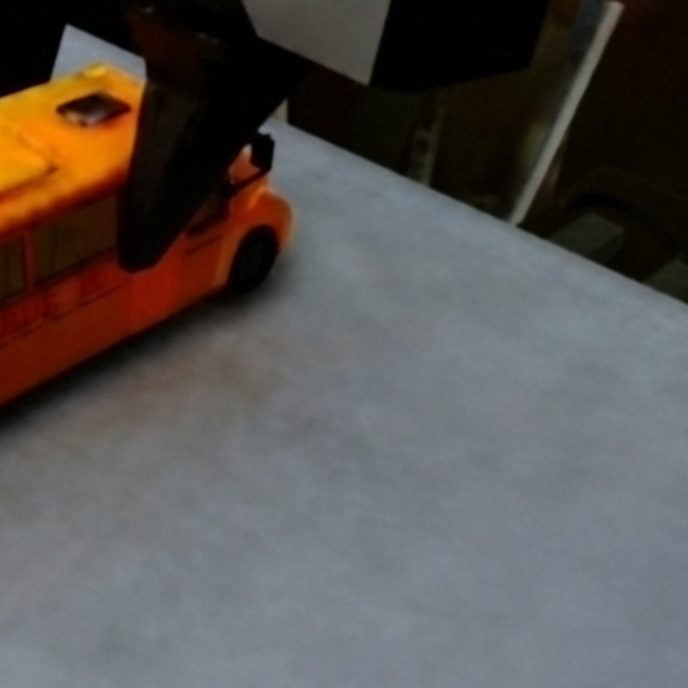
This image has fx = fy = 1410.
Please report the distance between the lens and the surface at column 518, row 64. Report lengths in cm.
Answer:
29.6
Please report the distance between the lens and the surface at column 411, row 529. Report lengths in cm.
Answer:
31.9
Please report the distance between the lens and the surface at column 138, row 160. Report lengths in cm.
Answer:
31.7
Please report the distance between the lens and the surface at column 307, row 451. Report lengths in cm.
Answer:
33.7
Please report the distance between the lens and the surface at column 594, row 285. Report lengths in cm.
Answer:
41.9
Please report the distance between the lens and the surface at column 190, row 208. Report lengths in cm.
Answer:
33.6
